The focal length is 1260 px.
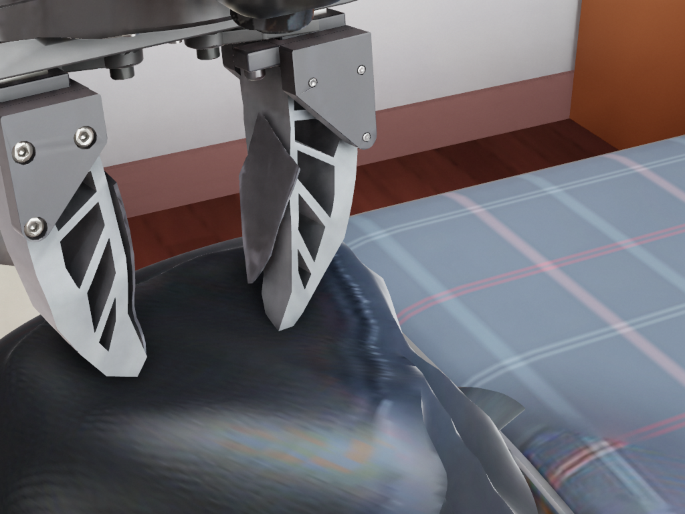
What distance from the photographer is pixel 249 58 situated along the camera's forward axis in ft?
1.058

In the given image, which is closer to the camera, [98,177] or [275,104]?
[98,177]

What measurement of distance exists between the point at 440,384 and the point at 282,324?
5.2 cm

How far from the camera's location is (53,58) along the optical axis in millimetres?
295

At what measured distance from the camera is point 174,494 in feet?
1.060

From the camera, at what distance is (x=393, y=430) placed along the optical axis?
33.8 cm

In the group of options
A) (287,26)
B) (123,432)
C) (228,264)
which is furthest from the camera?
(228,264)

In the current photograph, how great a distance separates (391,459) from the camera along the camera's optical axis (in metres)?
0.334

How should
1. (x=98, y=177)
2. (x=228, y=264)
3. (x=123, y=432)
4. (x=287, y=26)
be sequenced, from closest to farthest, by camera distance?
(x=287, y=26) → (x=98, y=177) → (x=123, y=432) → (x=228, y=264)

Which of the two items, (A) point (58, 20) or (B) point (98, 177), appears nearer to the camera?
(A) point (58, 20)

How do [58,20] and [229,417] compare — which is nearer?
[58,20]

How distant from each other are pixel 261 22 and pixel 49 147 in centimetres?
6.5

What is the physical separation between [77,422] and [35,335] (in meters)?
0.035

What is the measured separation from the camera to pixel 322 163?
0.354m

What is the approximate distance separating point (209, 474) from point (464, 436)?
9.9 cm

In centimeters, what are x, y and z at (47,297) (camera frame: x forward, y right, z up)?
(31.3, -7.3, -1.0)

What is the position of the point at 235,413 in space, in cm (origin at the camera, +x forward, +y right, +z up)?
(33.8, -2.9, -4.2)

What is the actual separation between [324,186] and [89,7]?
0.097m

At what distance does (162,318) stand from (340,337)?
0.052m

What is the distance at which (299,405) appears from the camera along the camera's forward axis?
1.122ft

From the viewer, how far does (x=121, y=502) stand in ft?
1.057

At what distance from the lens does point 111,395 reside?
340mm

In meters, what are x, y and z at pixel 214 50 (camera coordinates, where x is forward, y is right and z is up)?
(0.328, -0.033, 0.054)
